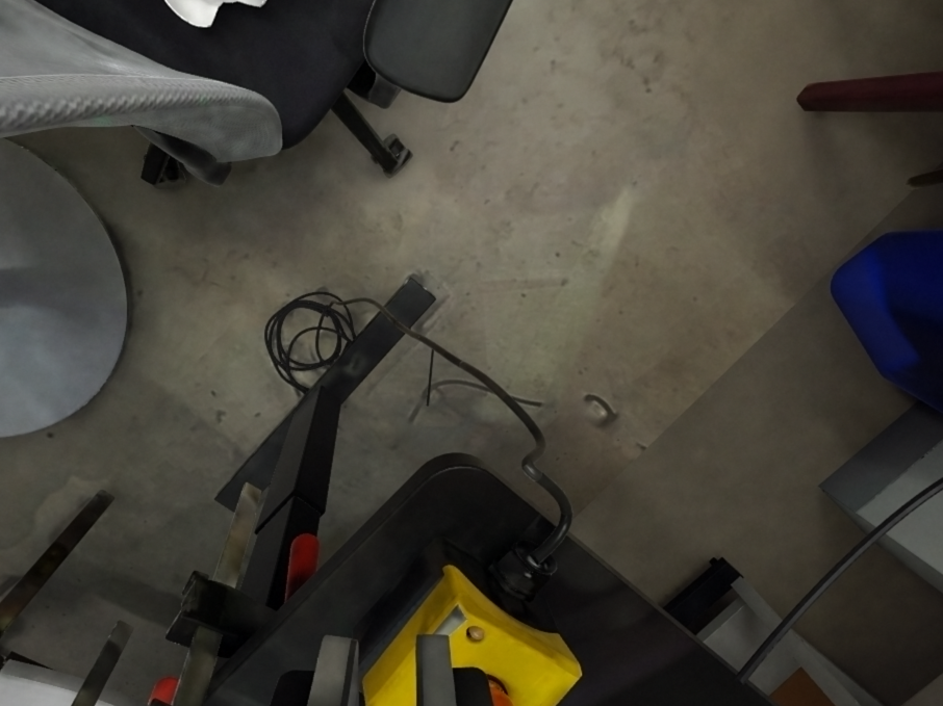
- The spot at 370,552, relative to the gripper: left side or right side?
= left
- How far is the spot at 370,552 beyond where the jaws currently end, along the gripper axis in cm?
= 17.9
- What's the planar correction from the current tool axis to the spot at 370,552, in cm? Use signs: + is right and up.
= [-2.0, -7.9]
